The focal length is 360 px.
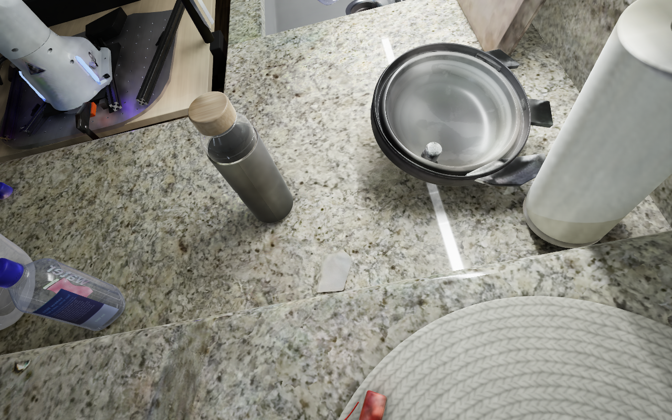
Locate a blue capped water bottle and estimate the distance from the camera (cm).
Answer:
(59,293), 45.2 cm

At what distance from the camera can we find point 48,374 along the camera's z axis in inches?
15.95

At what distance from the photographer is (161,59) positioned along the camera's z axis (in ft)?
3.068

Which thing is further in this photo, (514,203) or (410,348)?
(514,203)

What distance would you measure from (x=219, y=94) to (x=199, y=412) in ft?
1.116

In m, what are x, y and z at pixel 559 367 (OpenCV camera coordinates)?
(0.197, 0.138, 0.315)

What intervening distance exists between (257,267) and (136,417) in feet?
0.785

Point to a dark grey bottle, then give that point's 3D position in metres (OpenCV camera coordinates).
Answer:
(262, 188), at (-0.104, -0.031, 0.503)

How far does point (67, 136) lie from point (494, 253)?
3.210 ft

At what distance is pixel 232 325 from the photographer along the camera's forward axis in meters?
0.394

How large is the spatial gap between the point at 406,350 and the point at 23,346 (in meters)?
0.603

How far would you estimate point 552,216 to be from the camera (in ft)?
1.466

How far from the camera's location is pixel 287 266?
54.5cm

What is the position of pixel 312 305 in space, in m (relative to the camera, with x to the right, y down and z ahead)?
(-0.026, 0.104, 0.388)

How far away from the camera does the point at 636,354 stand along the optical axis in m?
0.309

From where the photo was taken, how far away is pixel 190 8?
2.876ft

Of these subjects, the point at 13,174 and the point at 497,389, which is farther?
the point at 13,174

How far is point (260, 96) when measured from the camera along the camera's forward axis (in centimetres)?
74.7

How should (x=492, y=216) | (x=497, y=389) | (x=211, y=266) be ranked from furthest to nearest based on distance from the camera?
(x=211, y=266) > (x=492, y=216) > (x=497, y=389)
